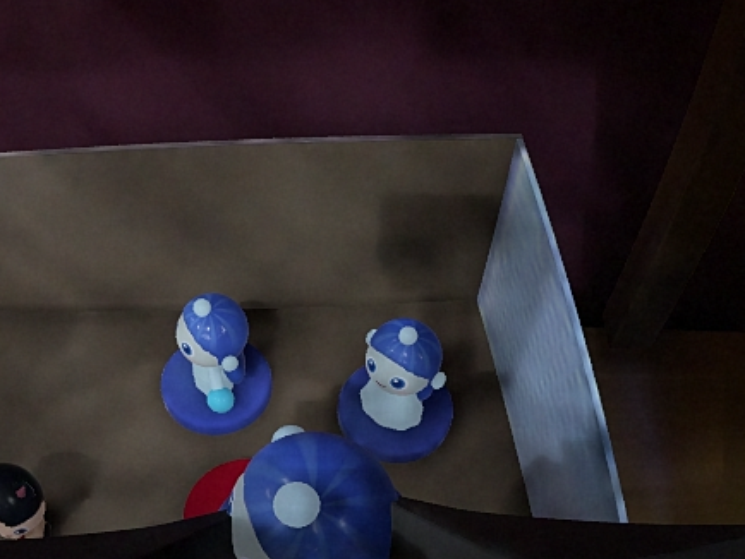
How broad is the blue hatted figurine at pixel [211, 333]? I'd put it at 0.042m.
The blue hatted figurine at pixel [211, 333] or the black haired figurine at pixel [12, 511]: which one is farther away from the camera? the blue hatted figurine
